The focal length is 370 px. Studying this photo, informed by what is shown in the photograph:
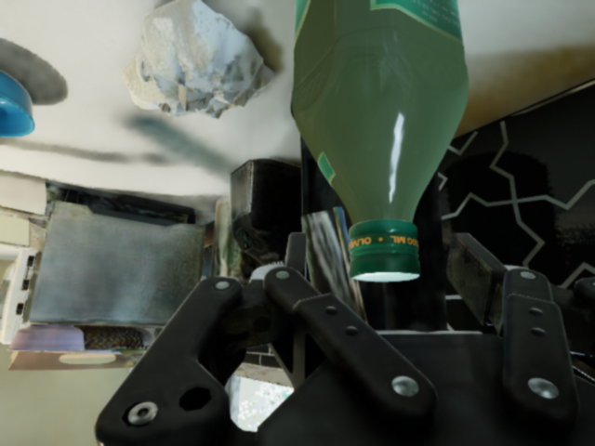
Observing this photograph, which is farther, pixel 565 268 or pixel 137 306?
pixel 137 306

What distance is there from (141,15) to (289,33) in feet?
0.426

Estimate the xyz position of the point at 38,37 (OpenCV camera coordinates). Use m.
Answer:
(-0.245, -0.175, 0.354)

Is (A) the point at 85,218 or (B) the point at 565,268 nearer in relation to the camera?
(B) the point at 565,268

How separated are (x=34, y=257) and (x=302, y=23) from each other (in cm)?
103.8

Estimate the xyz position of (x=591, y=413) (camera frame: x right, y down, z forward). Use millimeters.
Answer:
(57, 37, 72)

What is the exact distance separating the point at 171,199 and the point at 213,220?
0.528ft

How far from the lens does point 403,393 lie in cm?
6.8

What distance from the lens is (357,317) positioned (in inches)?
3.57

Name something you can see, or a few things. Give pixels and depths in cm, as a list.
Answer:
- green bottle (370, 68): 15.3 cm

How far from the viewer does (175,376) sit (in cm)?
7.9

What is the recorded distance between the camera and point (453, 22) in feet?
0.578

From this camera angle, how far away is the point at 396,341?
93 millimetres

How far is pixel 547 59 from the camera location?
370 millimetres

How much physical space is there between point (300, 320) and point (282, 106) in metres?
0.395

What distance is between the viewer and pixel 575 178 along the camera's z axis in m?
0.391

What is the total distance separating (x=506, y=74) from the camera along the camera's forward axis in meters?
0.392

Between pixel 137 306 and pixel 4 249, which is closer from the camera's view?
pixel 137 306
